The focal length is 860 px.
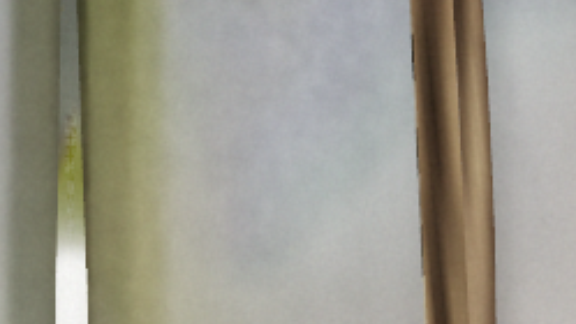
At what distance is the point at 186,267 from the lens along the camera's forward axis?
20.8 cm

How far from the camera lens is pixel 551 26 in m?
0.232

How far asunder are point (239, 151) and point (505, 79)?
2.92 inches

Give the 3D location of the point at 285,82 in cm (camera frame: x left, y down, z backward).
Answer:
(0.1, -2.0, -21.4)

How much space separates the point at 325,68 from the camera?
21.6 cm

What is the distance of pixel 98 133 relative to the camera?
0.203m

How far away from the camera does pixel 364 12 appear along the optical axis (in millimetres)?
219

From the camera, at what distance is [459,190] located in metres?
0.178

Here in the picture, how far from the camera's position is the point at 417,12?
0.178m

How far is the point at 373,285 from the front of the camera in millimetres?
220

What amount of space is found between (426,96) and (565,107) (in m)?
0.072

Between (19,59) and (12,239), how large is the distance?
0.042 m

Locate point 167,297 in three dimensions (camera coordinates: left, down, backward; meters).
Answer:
(0.029, 0.032, -0.207)

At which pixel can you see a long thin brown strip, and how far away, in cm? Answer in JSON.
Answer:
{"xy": [429, 8], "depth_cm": 17.8}

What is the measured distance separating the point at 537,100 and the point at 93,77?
11.6 cm
